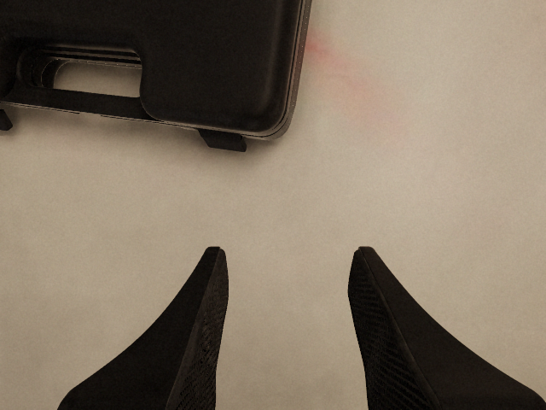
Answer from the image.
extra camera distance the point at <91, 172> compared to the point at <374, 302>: 18 cm
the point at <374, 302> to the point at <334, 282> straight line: 15 cm
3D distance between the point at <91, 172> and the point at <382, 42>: 22 cm
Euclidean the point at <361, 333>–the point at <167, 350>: 7 cm
